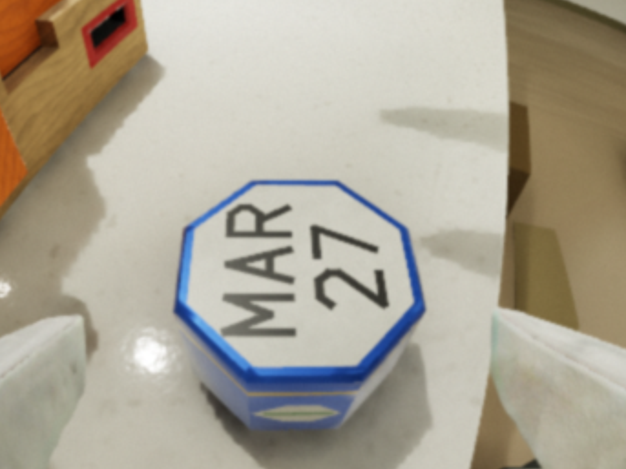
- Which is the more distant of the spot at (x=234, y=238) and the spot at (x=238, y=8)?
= spot at (x=238, y=8)
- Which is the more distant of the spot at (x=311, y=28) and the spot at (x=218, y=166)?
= spot at (x=311, y=28)
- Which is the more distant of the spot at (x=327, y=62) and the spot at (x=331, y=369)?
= spot at (x=327, y=62)
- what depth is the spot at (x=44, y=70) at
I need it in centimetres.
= 15.1
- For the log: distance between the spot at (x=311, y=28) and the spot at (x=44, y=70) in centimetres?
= 14.5
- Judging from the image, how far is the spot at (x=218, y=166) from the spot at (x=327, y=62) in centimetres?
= 8.8
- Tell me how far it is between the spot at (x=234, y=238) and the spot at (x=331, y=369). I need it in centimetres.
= 3.7
